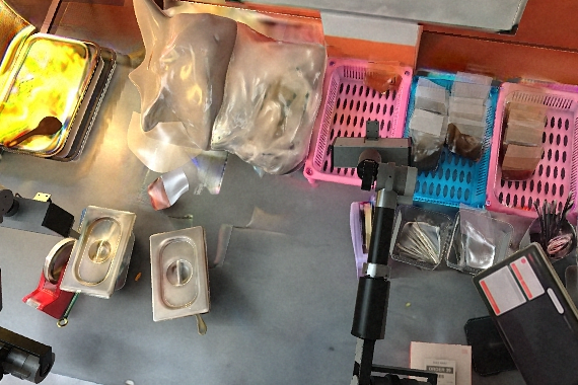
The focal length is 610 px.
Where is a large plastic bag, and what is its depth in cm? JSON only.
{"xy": [270, 83], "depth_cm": 131.2}
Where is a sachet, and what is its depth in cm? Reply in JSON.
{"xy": [471, 93], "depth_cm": 136.6}
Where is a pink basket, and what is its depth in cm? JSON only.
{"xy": [309, 172], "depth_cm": 132.7}
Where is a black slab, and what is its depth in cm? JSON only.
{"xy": [540, 347], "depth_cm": 111.8}
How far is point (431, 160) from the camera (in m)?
1.357
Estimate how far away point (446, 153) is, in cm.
137.8
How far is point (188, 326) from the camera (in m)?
1.287
